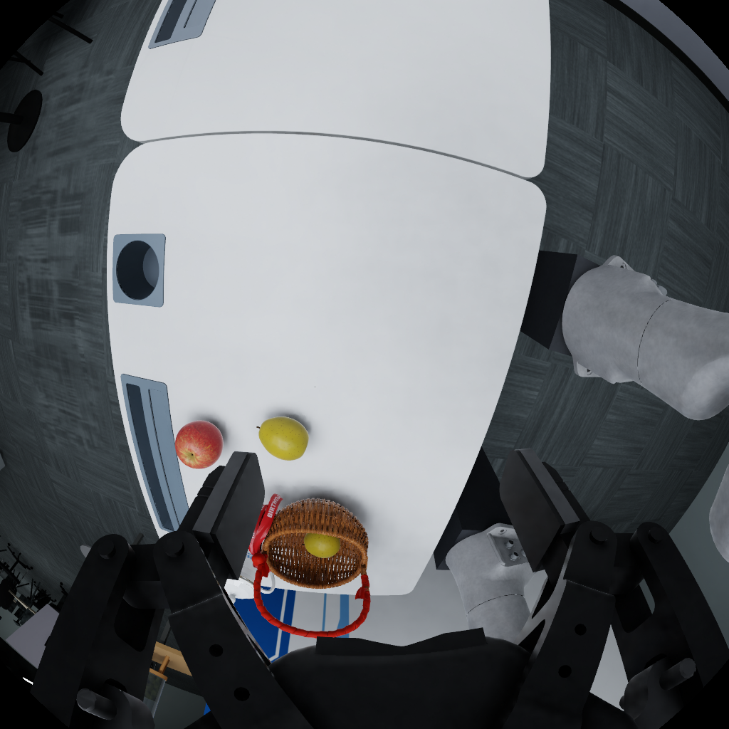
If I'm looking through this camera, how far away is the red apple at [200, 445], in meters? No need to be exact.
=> 0.39
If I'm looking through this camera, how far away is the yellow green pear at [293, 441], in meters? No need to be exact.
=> 0.40
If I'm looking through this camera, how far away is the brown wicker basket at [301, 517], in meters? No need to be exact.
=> 0.41
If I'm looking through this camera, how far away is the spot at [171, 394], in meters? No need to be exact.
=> 0.43
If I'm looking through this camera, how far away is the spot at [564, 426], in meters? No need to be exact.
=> 1.32
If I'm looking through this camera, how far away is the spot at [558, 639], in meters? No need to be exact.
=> 0.03
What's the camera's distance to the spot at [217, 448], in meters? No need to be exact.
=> 0.41
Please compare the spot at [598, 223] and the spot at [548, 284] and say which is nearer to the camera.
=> spot at [548, 284]
